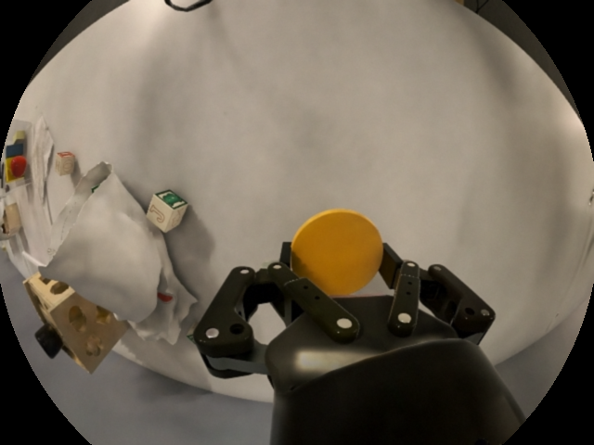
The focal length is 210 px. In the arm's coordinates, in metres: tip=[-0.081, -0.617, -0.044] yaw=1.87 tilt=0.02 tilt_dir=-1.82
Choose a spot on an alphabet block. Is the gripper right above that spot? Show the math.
Alphabet block: pixel (68, 163)
Where the gripper would land: (328, 233)
Gap right in the image ≈ -0.399 m
Gap up in the image ≈ 0.104 m
Image right, in the arm's axes = (cos(yaw), sin(yaw)) = (cos(1.87), sin(1.87)) = (-0.295, 0.956)
Image up, in the arm's axes = (-sin(yaw), cos(yaw)) = (-0.956, -0.295)
Move = gap right × image right + gap up × image up = -0.399 × (-0.295, 0.956) + 0.104 × (-0.956, -0.295) = (0.018, -0.412) m
New position = tip + move = (-0.081, -0.617) + (0.018, -0.412) = (-0.063, -1.029) m
Length of the move = √(0.018² + (-0.412)²) = 0.412 m
Lined up (within 0.02 m)? 0.412 ≥ 0.02, so no
